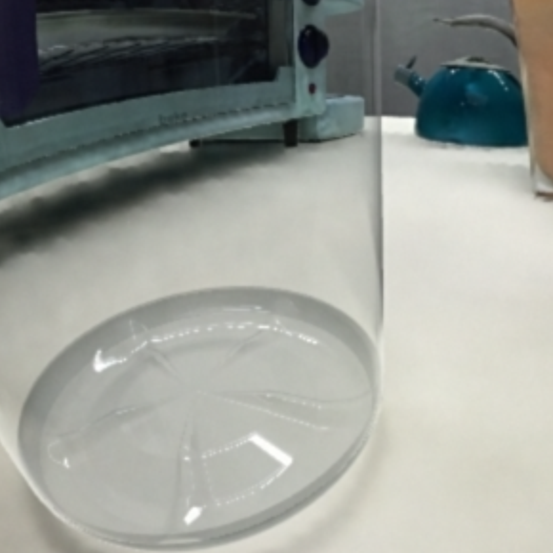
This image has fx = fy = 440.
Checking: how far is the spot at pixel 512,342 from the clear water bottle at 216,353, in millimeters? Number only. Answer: 80
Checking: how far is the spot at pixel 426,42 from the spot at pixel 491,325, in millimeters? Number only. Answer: 1046
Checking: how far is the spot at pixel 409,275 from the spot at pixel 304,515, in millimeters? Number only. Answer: 87
